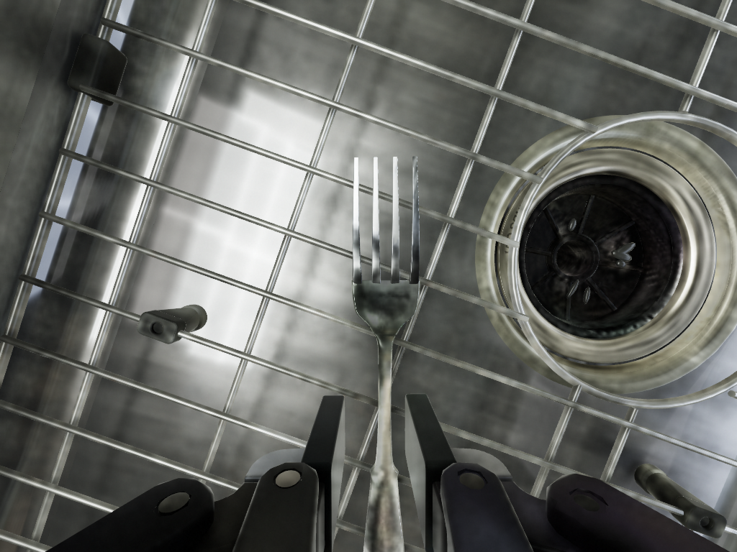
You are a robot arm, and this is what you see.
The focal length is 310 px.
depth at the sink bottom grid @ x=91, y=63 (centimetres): 12.4
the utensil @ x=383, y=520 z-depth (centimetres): 12.4
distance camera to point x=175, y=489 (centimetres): 5.8
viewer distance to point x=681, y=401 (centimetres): 13.1
